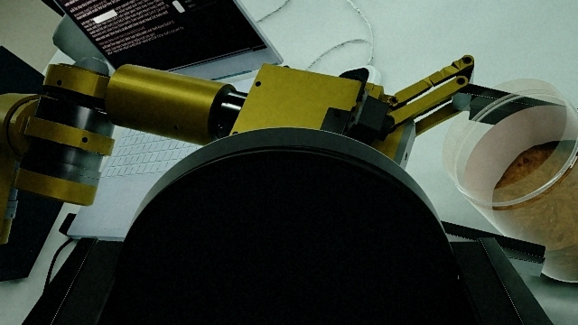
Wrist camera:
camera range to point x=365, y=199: 158 millimeters
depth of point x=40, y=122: 528 millimeters
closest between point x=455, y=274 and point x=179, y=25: Point x=455, y=274
